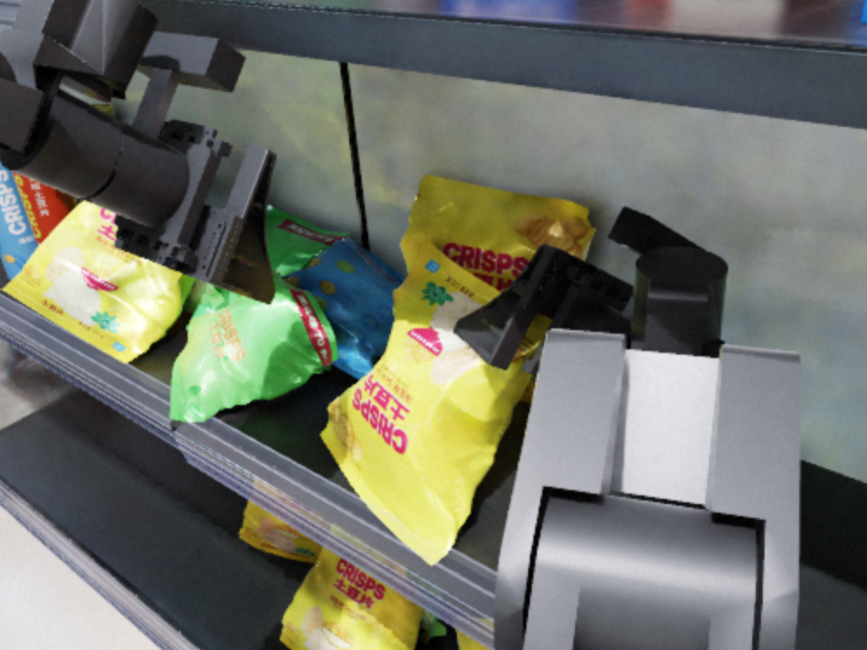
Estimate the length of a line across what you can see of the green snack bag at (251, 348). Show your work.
True span: about 18.9 cm
Endpoints: (170, 396), (321, 307)
Apparent span = sqrt((321 - 170)^2 + (396 - 307)^2) = 175 px
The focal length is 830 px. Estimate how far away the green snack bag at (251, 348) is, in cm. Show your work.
Depth = focal length * true span / apparent span = 830 * 18.9 / 175 = 89.6 cm
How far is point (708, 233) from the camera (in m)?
0.712
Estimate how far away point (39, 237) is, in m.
1.150
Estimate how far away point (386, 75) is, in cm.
87.4
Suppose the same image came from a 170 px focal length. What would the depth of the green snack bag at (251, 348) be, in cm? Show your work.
Depth = focal length * true span / apparent span = 170 * 18.9 / 175 = 18.4 cm
